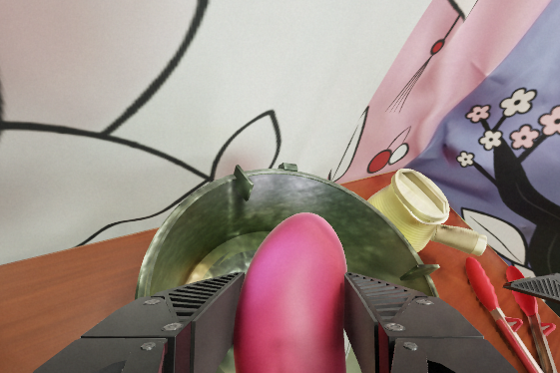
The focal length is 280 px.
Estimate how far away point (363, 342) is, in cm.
9.3
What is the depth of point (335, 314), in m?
0.120
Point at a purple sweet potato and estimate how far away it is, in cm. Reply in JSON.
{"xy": [269, 365], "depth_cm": 10.1}
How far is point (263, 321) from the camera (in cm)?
10.8
